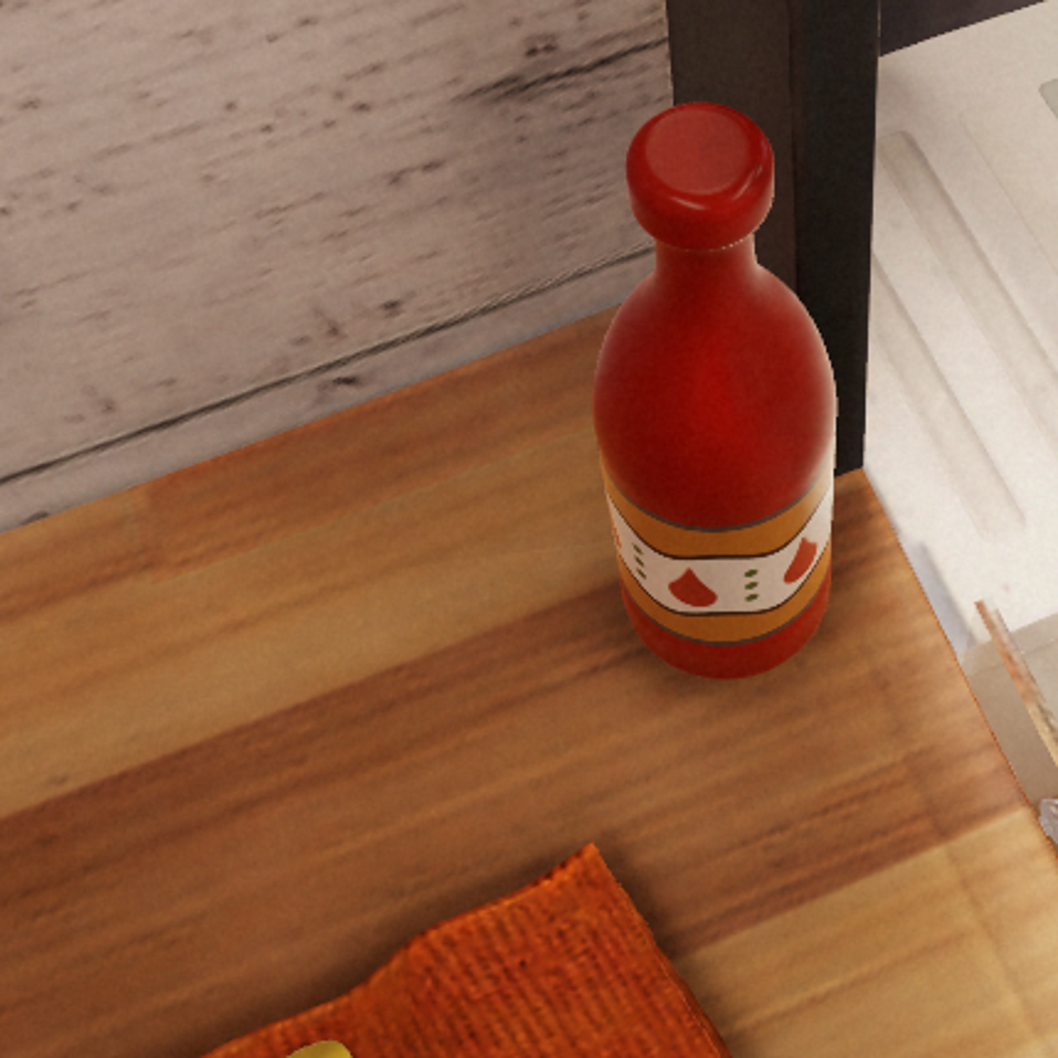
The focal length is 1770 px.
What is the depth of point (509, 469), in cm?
29.7
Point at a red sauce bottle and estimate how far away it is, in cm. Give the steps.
Location: (701, 432)
Endpoints: (592, 392), (835, 392)
Apparent size = 835 - 592 = 243 px
True size: about 3.1 cm
Depth = focal length * true size / apparent size = 1770 * 3.1 / 243 = 22.6 cm
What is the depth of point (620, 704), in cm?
27.4
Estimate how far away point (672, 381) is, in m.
0.213
